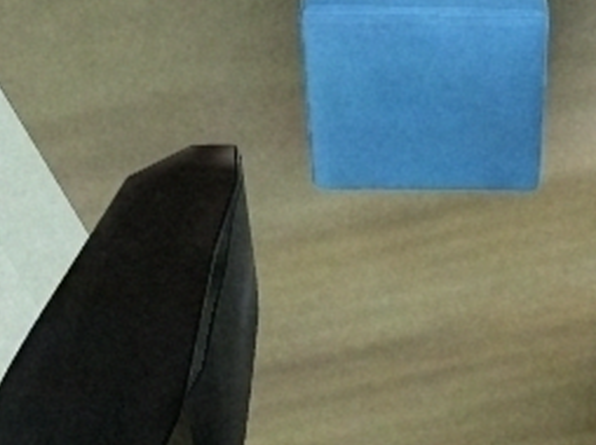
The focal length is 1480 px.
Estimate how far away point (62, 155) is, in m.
0.223
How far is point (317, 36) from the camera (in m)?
0.176
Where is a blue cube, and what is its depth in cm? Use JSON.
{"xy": [437, 57], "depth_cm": 17.8}
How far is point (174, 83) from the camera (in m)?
0.215
